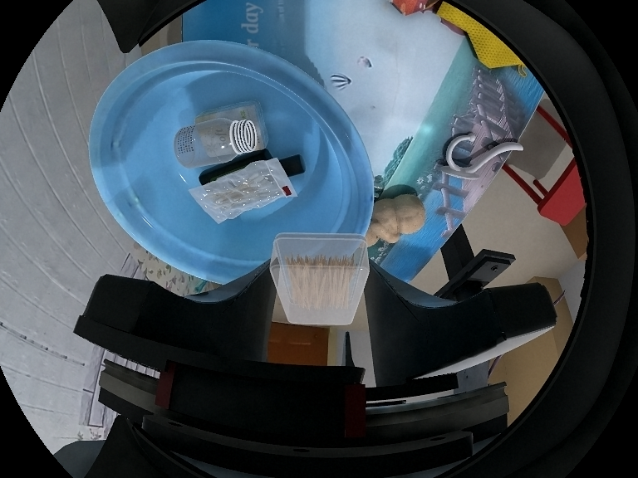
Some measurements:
The clear toothpick box @ x=341, y=266 further away than the white hook @ x=470, y=172?
[1] No
[2] Yes
Answer: [1]
How far apart are the clear toothpick box @ x=341, y=266 and the clear plastic bottle @ x=201, y=144 in real space, point to point?
[1] 6.0 inches
[2] 11.3 inches
[3] 21.4 inches
Answer: [1]
How much distance lies between the white hook @ x=470, y=172 and pixel x=438, y=188, point to point?
[1] 3.5 inches
[2] 2.0 inches
Answer: [2]
Which is nearer to the camera, would you say: the clear plastic bottle @ x=201, y=144 or pixel x=557, y=216?
[1] the clear plastic bottle @ x=201, y=144
[2] pixel x=557, y=216
Answer: [1]
Work out how far the small red stool @ x=566, y=207 is from pixel x=491, y=116.
[1] 68.0 inches
[2] 31.2 inches
[3] 148.3 inches
[4] 323.2 inches
Answer: [2]
How far is the small red stool @ x=566, y=207 from me, looking through this camera?
[1] 9.7 inches
[2] 2.3 inches
[3] 4.7 inches
[4] 20.3 inches
Answer: [4]
Please tell me the depth of pixel x=434, y=13 as seen from the camera.
[1] 2.5 inches
[2] 4.5 inches
[3] 1.4 inches
Answer: [2]
